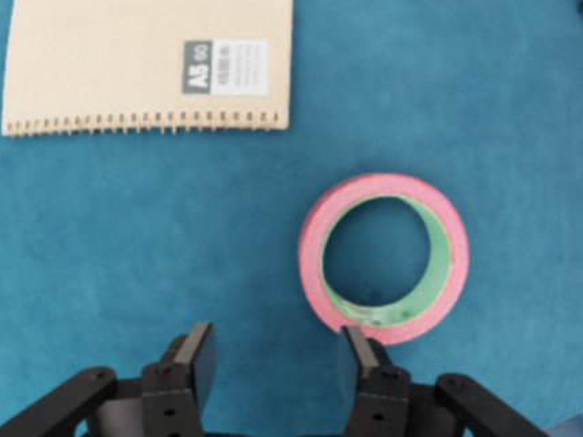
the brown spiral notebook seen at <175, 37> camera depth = 25.5 cm
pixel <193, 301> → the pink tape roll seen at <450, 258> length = 17.1 cm
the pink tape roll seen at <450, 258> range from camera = 24.1 cm
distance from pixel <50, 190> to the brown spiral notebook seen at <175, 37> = 13.8 cm
